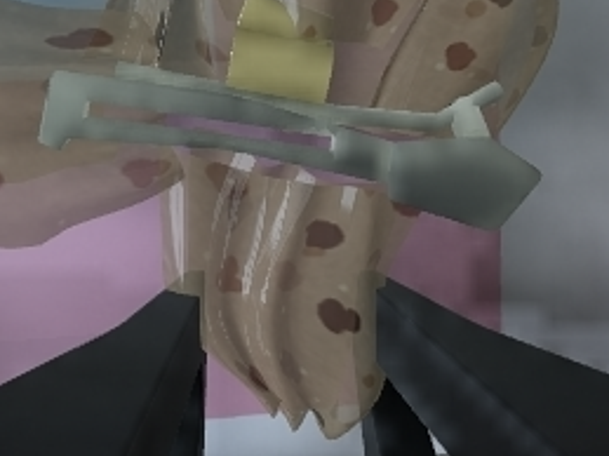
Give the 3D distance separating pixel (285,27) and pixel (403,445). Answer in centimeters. 5.5 cm.
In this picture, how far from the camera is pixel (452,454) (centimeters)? 7.5 cm.
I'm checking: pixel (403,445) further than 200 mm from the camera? No.
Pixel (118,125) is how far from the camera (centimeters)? 8.4 cm.
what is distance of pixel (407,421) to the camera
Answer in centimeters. 10.6 cm.
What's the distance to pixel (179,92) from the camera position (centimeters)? 8.4 cm.
